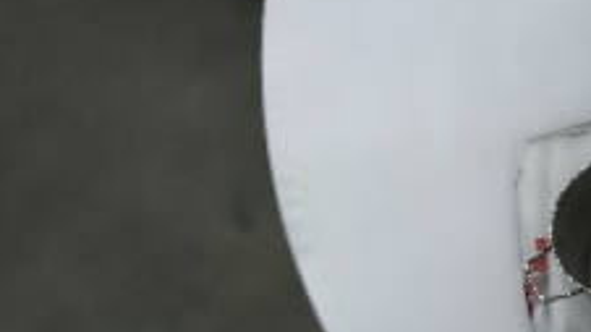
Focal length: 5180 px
<question>Find the depth of the spot at (150, 1).</question>
<answer>I'd say 4.16 m.</answer>
<question>Find the depth of the spot at (336, 118).</question>
<answer>I'd say 3.19 m.</answer>
<question>Find the depth of the spot at (432, 244).</question>
<answer>I'd say 3.13 m.</answer>
<question>Find the depth of the spot at (152, 50).</question>
<answer>I'd say 4.14 m.</answer>
<question>Find the depth of the spot at (571, 304).</question>
<answer>I'd say 3.07 m.</answer>
<question>Find the depth of the spot at (152, 116).</question>
<answer>I'd say 4.12 m.</answer>
<question>From this vantage point, how far off is the spot at (111, 16)?</question>
<answer>Around 4.17 m.</answer>
<question>what's the real distance the spot at (111, 16) to the spot at (336, 118)</question>
<answer>Approximately 1.00 m.</answer>
